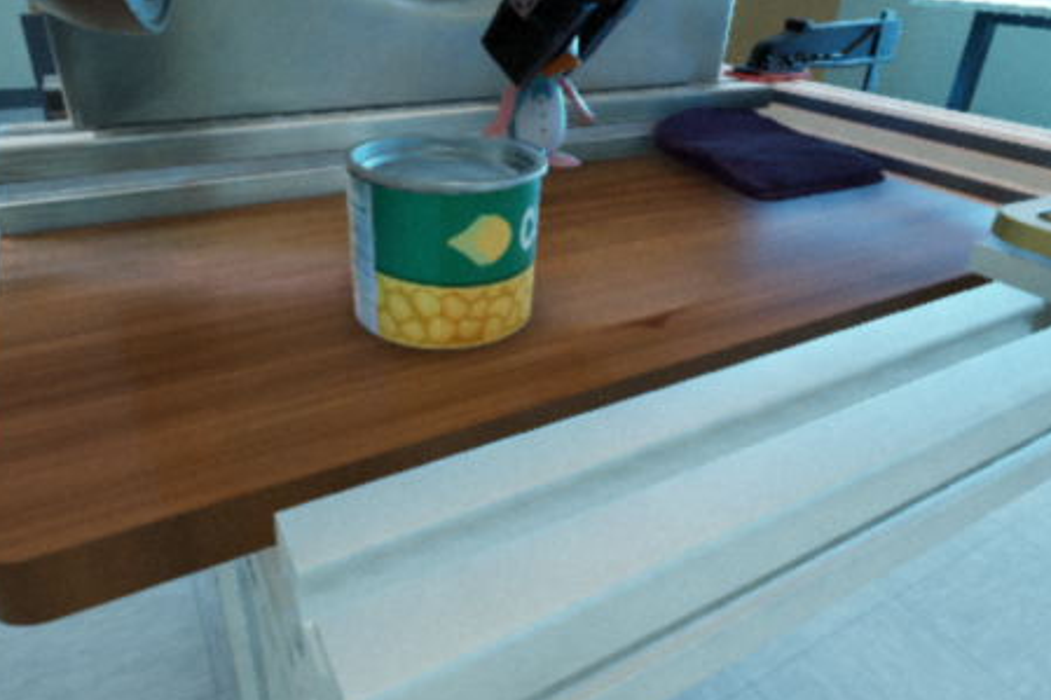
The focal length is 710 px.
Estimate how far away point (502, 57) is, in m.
0.296
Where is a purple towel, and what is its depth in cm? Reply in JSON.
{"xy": [703, 146], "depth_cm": 41.5}
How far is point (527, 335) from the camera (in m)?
0.239
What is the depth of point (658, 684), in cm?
11.8
